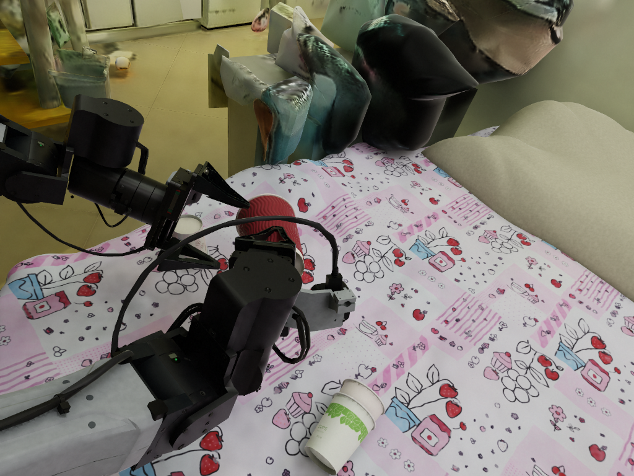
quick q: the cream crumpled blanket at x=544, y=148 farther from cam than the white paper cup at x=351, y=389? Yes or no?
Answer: Yes
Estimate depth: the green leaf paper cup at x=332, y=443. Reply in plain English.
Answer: Maybe 533 mm.
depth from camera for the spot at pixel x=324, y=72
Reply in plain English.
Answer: It's 975 mm away.
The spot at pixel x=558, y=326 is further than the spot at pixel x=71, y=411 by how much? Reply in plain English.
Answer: It's 560 mm deeper.
